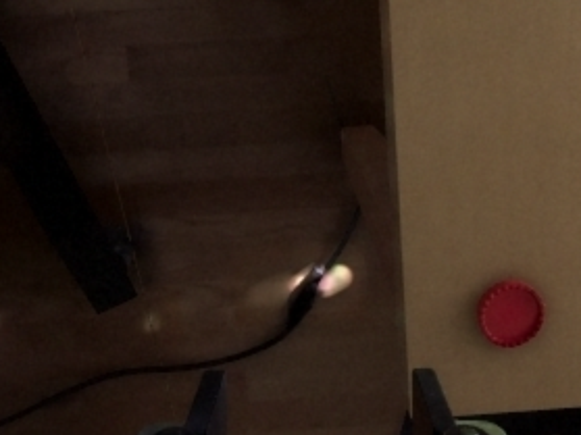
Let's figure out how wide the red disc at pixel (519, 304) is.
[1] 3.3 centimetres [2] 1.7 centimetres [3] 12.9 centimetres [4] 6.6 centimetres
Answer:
[1] 3.3 centimetres
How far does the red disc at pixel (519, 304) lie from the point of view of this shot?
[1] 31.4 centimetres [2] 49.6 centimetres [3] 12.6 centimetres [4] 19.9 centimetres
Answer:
[1] 31.4 centimetres
